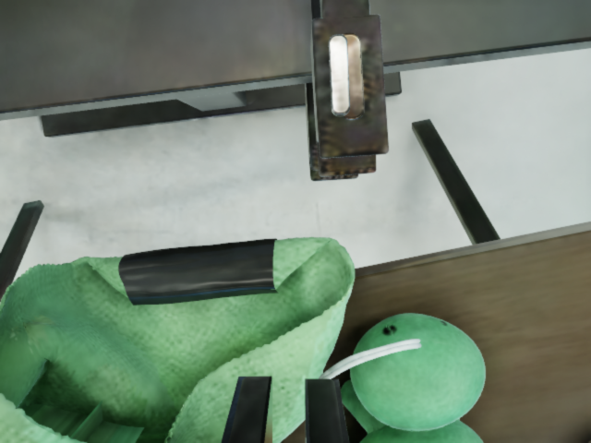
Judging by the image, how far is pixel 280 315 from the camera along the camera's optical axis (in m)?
0.17

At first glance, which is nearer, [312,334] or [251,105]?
[312,334]

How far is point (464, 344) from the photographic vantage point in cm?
15.6

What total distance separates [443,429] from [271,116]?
76.1cm

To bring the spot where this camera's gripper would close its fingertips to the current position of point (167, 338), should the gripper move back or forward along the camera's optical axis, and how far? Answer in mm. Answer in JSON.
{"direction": "forward", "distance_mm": 51}

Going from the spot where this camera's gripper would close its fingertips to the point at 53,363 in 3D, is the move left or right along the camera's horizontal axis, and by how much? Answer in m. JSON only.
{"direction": "left", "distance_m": 0.062}

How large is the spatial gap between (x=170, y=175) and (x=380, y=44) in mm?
802

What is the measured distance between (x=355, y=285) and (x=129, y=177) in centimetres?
77.8

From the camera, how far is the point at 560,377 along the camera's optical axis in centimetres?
18.1

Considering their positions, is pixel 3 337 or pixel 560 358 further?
pixel 560 358

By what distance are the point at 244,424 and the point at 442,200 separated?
836mm

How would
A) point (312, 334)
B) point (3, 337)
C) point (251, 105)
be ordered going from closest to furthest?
1. point (3, 337)
2. point (312, 334)
3. point (251, 105)

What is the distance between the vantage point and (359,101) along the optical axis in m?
0.12

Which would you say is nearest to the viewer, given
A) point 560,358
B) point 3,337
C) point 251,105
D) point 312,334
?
point 3,337

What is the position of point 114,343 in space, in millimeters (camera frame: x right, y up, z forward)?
(-54, -36, 158)

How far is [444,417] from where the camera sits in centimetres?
15.2

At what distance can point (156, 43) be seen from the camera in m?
0.17

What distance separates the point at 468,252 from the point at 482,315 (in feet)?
0.07

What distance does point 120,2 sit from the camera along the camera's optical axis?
0.539 ft

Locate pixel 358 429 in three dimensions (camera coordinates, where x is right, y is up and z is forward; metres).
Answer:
(0.022, -0.072, 0.184)

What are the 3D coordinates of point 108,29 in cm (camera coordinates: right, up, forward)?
(-5.8, 6.0, 16.5)

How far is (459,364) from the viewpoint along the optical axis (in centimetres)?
15.2

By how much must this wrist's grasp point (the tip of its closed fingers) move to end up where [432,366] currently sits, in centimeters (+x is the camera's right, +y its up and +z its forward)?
(4.1, 0.2, 3.4)

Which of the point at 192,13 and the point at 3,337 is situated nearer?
the point at 3,337

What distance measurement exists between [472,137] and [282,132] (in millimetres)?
315

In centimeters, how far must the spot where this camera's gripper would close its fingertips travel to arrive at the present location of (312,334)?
3.5

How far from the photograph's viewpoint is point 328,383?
11.1 cm
